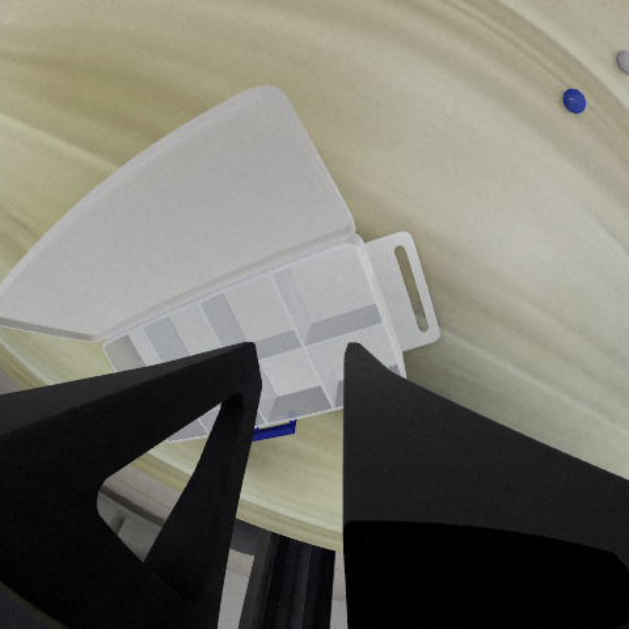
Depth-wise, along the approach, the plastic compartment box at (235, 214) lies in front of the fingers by 13 mm.
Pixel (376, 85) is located 103 mm from the end effector's fingertips.
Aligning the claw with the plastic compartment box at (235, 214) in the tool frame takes 18 mm to the left and 38 mm up.
